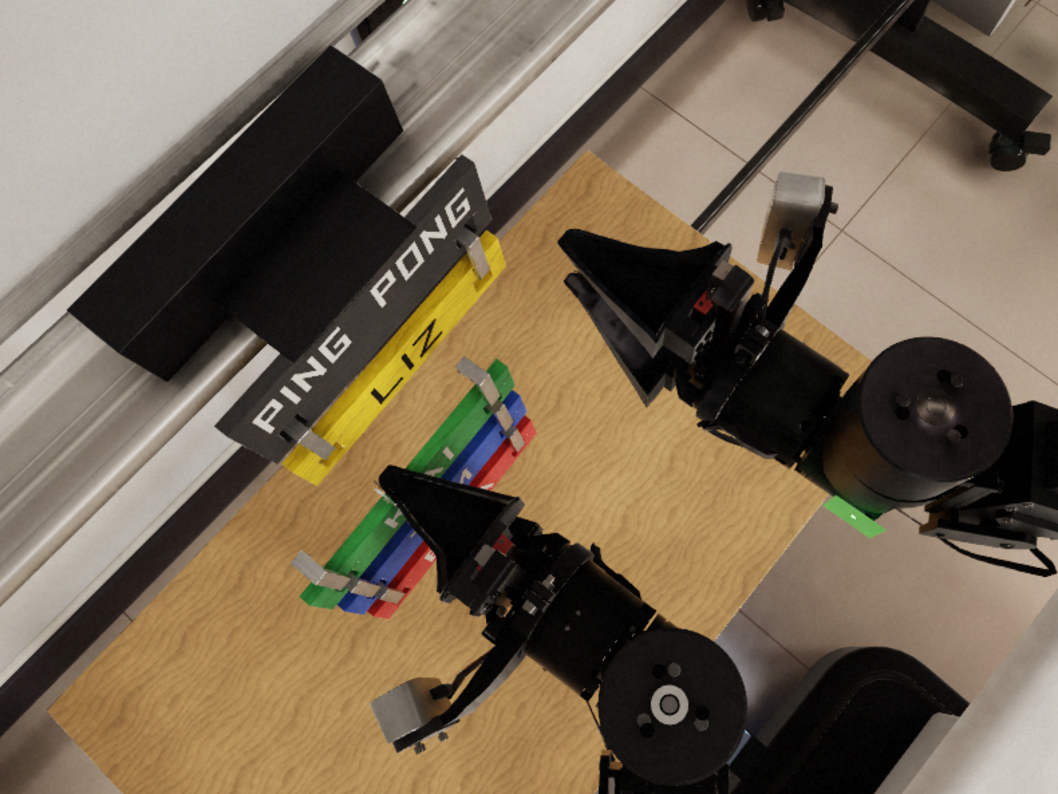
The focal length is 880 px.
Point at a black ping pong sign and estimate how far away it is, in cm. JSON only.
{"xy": [347, 295], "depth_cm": 37.8}
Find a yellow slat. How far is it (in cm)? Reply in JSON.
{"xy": [390, 378], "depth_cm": 46.2}
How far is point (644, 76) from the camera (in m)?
1.547
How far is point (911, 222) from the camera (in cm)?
147.5
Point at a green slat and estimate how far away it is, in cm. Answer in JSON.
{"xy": [359, 559], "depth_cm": 46.5}
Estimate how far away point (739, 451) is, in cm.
72.3
